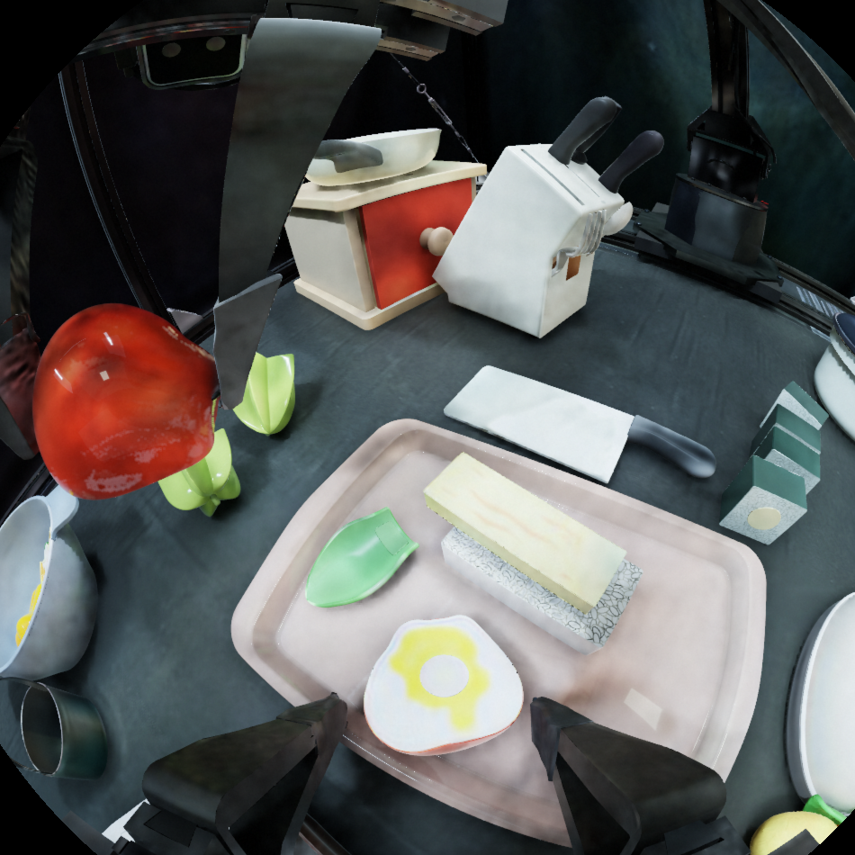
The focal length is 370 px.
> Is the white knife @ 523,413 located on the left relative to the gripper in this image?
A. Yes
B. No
B
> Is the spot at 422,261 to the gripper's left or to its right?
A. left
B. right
A
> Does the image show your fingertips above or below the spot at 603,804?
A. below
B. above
B
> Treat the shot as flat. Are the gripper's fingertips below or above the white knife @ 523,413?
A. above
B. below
B
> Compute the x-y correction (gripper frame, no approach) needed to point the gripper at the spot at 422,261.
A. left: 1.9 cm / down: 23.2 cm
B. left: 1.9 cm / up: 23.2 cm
B
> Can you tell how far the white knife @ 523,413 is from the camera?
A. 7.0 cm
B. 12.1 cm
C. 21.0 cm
C
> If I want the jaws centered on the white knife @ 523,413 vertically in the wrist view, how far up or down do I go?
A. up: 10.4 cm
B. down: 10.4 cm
A
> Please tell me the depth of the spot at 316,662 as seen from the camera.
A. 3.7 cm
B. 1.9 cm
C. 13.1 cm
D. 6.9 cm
C
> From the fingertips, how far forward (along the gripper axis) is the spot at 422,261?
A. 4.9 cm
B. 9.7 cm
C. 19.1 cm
C
